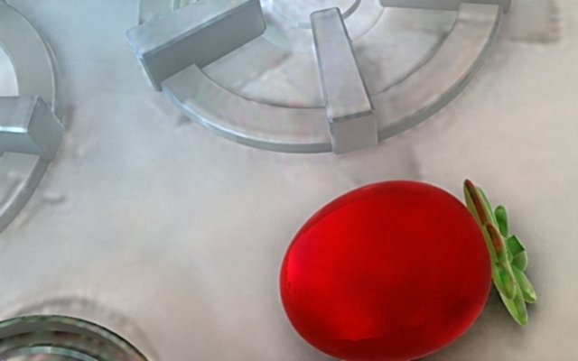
nearer the camera, the spot at pixel <264, 202> or the red toy strawberry @ <384, 259>:
the red toy strawberry @ <384, 259>
camera depth of the spot at pixel <444, 119>:
0.254 m
the spot at pixel <116, 180> observed depth:
0.260 m
the spot at pixel <39, 288> camera range:
0.245 m
3D dist the red toy strawberry @ <384, 259> to the spot at pixel <116, 180>:
0.112 m
